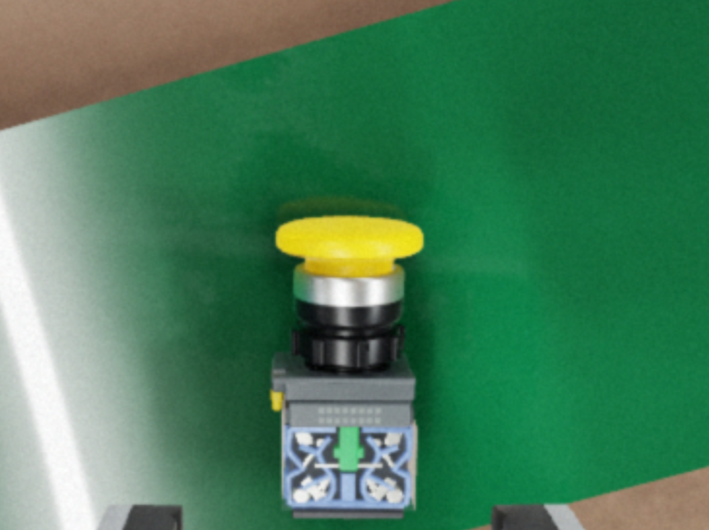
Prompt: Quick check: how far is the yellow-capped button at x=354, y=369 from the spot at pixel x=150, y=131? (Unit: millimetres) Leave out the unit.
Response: 89

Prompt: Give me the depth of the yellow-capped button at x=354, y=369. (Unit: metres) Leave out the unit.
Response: 0.263

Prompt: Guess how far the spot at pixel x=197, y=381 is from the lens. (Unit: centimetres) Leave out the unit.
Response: 29.4

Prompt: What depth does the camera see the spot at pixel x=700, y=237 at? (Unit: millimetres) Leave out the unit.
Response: 296

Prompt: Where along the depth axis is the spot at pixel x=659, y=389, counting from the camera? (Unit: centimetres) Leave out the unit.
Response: 30.1

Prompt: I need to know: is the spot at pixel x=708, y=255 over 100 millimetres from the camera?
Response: yes

